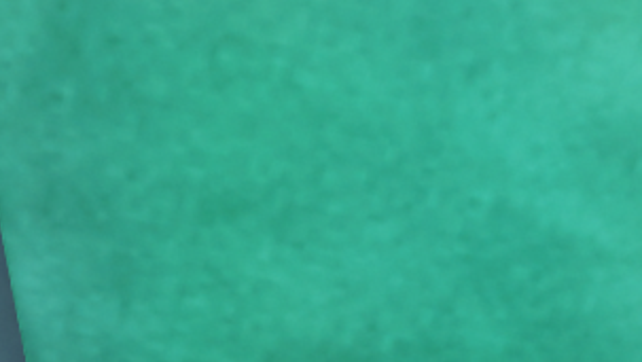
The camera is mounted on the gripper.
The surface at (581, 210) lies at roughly 12.2 cm from the camera.
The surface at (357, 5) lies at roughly 11.6 cm from the camera.
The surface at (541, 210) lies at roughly 12.2 cm from the camera.
